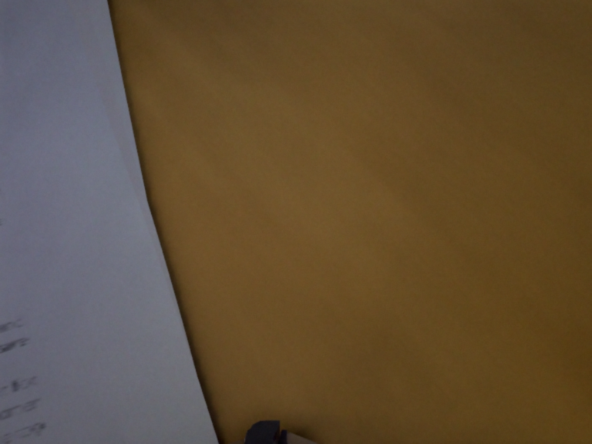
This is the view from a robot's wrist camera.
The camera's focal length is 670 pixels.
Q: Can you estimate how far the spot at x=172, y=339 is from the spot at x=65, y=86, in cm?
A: roughly 8.0 centimetres
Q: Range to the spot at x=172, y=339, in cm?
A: Its depth is about 13.2 centimetres.
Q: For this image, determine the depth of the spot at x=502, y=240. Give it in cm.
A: Maybe 15.2 centimetres.
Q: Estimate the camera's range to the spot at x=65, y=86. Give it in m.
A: Around 0.174 metres.
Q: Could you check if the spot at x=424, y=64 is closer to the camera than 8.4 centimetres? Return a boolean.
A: false
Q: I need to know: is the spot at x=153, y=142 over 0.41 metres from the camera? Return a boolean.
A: false
